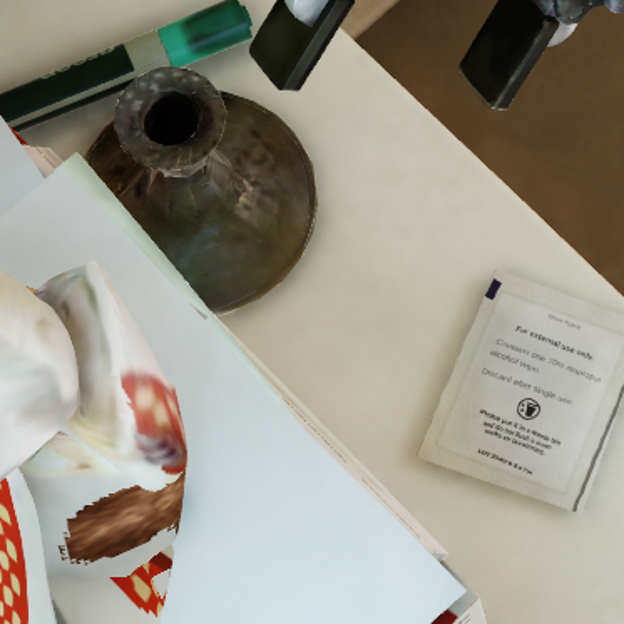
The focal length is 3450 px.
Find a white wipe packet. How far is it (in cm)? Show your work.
Pixel: (509, 385)
Edges: (498, 484), (568, 294)
Span in the image = √((568 - 498)² + (484 - 294)²) = 202 px
Actual span ≈ 8.1 cm
Depth = focal length × actual span / span in the image = 3450 × 8.1 / 202 = 138.3 cm
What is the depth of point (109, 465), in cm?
108.9
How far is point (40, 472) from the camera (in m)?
1.097
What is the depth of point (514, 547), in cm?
130.9
